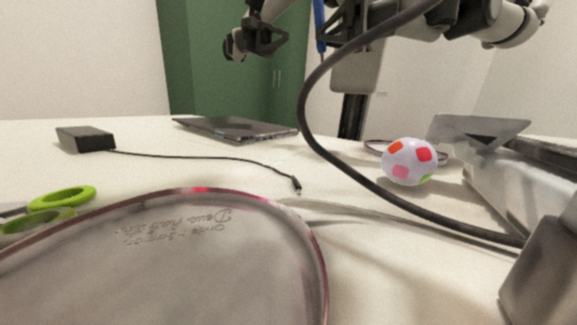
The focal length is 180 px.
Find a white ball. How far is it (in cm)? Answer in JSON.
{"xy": [398, 161], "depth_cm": 23.7}
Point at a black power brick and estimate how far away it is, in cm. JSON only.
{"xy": [77, 135], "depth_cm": 28.2}
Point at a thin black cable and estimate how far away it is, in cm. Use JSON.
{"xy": [295, 181], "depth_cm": 22.9}
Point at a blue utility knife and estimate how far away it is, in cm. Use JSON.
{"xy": [318, 20], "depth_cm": 36.9}
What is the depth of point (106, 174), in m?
0.23
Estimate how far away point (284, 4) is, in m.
0.67
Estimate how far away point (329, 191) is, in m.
0.23
